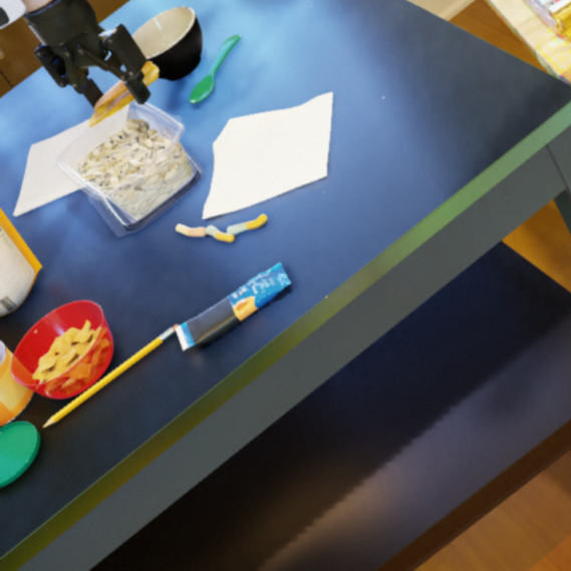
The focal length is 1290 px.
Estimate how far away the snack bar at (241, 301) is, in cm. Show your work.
Actual span: about 13.2 cm
Endpoints: (180, 342), (285, 274)
Span in the image = sqrt((285 - 180)^2 + (342 - 274)^2) = 125 px
Distance from the camera = focal length * actual span / span in the image = 1290 * 13.2 / 125 = 136.2 cm
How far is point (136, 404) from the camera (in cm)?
134.6
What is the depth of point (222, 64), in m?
1.794
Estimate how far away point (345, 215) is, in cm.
140.6
